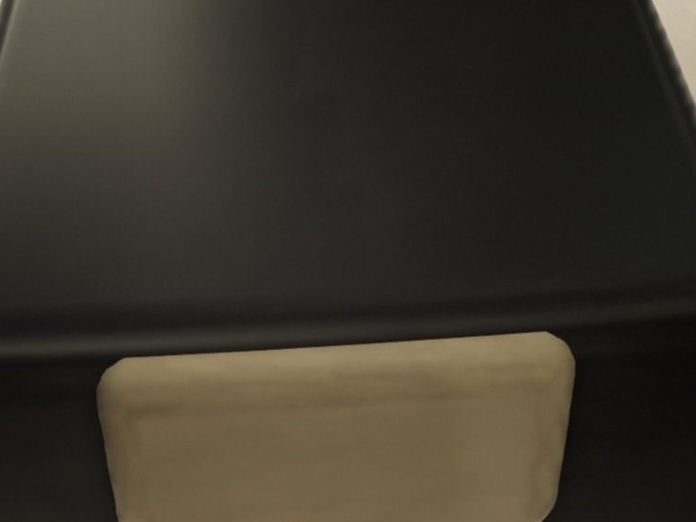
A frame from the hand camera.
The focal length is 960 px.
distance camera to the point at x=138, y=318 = 6cm
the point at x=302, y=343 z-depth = 6cm
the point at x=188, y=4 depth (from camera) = 8cm
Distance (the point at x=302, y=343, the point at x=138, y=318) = 1cm
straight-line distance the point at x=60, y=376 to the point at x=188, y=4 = 4cm
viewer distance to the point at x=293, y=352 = 6cm
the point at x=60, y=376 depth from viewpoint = 6cm
